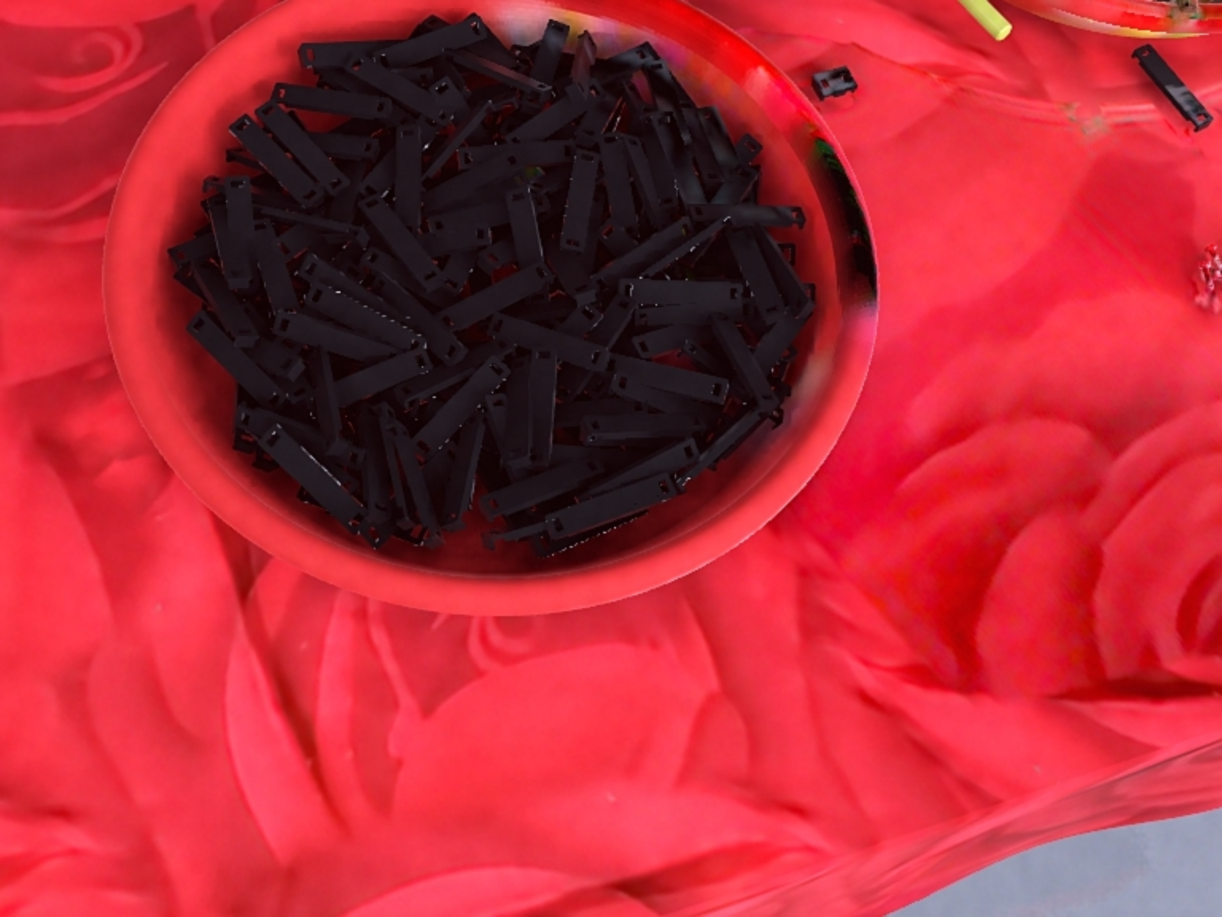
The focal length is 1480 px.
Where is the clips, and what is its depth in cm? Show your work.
Position in the image: (390, 201)
Endpoints: (205, 348), (804, 216)
Apparent span = √((804 - 205)² + (348 - 216)²) = 613 px
Real span ≈ 20.9 cm
Depth = focal length × real span / apparent span = 1480 × 20.9 / 613 = 50.5 cm
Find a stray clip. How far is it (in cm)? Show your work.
Position in the image: (1160, 72)
Endpoints: (1138, 47), (1205, 127)
Apparent span = √((1205 - 1138)² + (127 - 47)²) = 104 px
Real span ≈ 4.3 cm
Depth = focal length × real span / apparent span = 1480 × 4.3 / 104 = 61.2 cm
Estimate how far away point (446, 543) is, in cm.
47.9
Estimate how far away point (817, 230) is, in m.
0.527
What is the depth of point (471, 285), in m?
0.514
